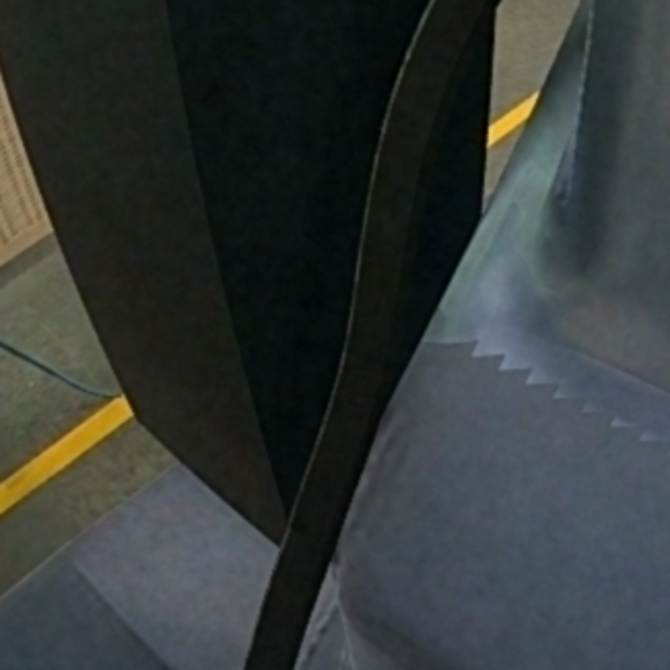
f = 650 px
**Point (442, 170) closer than 15 inches to the lens?**
Yep

**If I'm looking through this camera, how far away is point (631, 95)? No need to be exact. Tell me briefly.**
About 4 inches from the camera.

**How far off is point (114, 178) from whoever took this picture? No need to be exact. Answer in a sentence.**
It's roughly 8 inches from the lens.

**how far is point (640, 227) from point (104, 246) in real life
No need to be exact. Tell me briefly.**
Around 7 inches, point to point.

